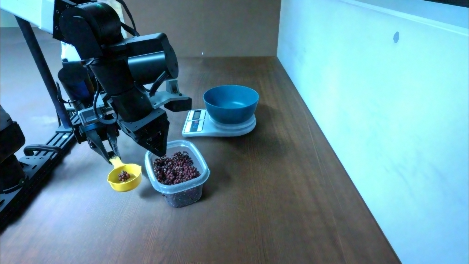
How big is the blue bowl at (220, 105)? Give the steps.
Real span ≈ 14.9 cm
Edge pixels: (205, 104), (257, 104)
Apparent span = 257 − 205 = 52 px
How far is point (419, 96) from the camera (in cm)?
41.2
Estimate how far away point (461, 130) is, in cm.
34.0
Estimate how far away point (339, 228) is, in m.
0.522
